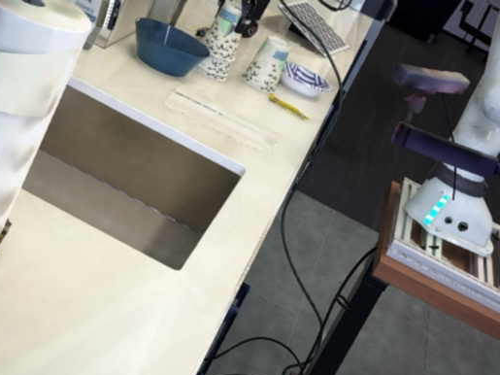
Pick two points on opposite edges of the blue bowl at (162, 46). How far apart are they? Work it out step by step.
Real size ≈ 14.6 cm
Edges: (136, 34), (197, 65)
Size in pixels = sqrt((197 - 136)^2 + (65 - 34)^2) = 68 px
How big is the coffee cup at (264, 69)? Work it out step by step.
Real size ≈ 13.4 cm
Edges: (256, 88), (280, 38)
Size in pixels = sqrt((280 - 256)^2 + (88 - 38)^2) = 55 px
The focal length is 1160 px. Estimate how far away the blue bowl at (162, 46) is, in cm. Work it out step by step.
Distance = focal length * real size / size in pixels = 1160 * 14.6 / 68 = 249.1 cm
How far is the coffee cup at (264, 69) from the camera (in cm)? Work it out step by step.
Distance = focal length * real size / size in pixels = 1160 * 13.4 / 55 = 282.6 cm
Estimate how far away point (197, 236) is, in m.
2.217
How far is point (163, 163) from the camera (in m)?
2.208
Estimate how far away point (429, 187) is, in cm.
262.7
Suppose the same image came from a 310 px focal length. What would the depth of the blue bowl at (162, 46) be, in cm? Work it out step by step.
Distance = focal length * real size / size in pixels = 310 * 14.6 / 68 = 66.6 cm
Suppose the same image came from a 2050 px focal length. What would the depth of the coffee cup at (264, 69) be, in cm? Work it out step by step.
Distance = focal length * real size / size in pixels = 2050 * 13.4 / 55 = 499.5 cm
